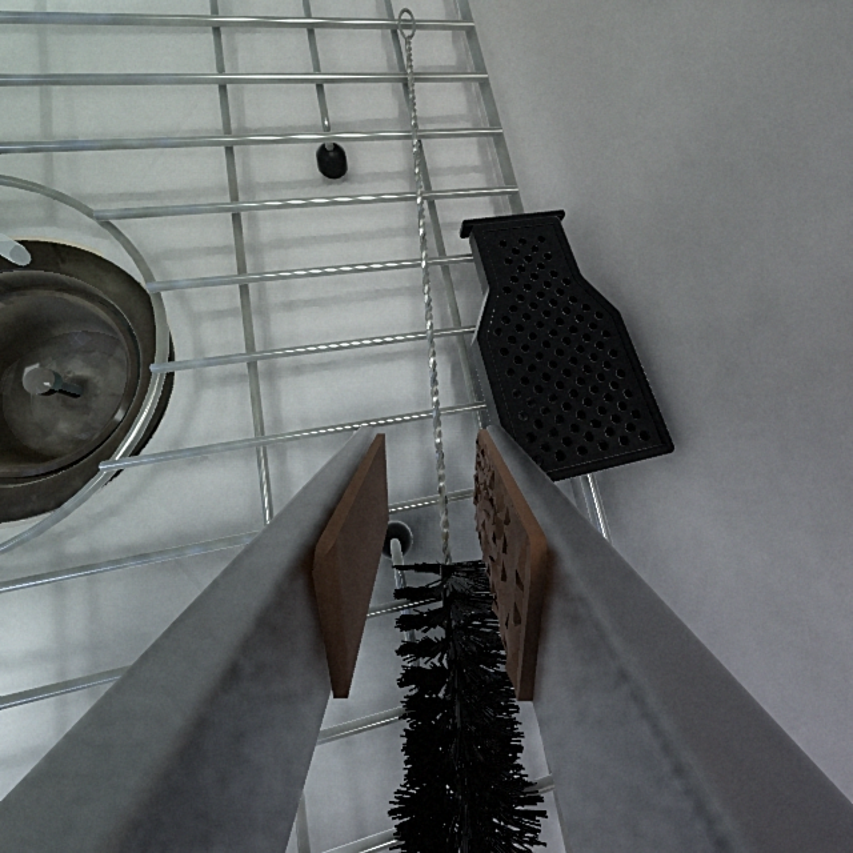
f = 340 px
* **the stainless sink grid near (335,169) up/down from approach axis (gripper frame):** 10.1 centimeters up
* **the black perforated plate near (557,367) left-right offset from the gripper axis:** 4.0 centimeters right
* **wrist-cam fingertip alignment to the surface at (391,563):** 1.4 centimeters left / 4.5 centimeters down
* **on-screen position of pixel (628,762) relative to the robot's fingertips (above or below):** below
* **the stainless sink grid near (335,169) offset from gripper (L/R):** 4.0 centimeters left
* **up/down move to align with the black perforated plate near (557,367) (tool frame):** 2.5 centimeters up
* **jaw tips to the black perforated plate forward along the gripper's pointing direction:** 2.9 centimeters
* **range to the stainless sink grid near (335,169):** 14.2 centimeters
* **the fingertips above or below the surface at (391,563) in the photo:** above
